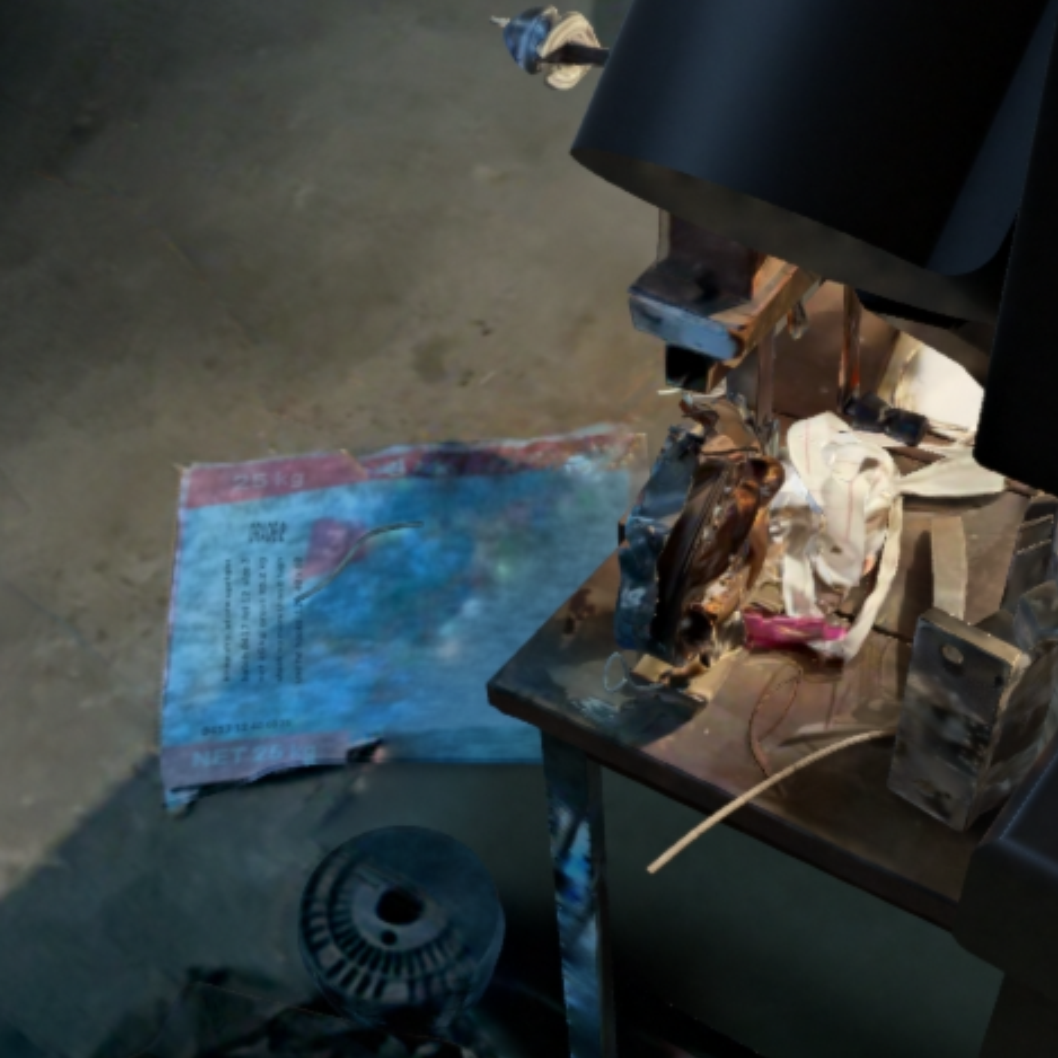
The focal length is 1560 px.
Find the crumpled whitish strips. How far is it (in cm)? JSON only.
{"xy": [847, 513], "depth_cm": 99.4}
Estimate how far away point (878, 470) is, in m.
1.04
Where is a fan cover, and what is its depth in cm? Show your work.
Pixel: (438, 921)
Edges: (300, 908), (500, 948)
Size in the image = sqrt((500 - 300)**2 + (948 - 908)**2) = 204 px
Real size ~ 21.8 cm
Depth = focal length * real size / size in the image = 1560 * 21.8 / 204 = 166.7 cm
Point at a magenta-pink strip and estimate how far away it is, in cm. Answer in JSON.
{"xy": [813, 637], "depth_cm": 96.7}
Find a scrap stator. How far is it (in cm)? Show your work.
Pixel: (689, 594)
Edges: (643, 654), (748, 426)
Size in the image = sqrt((748 - 643)**2 + (654 - 426)**2) = 251 px
Real size ~ 13.4 cm
Depth = focal length * real size / size in the image = 1560 * 13.4 / 251 = 83.3 cm
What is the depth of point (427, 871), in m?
1.69
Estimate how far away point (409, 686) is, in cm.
196.3
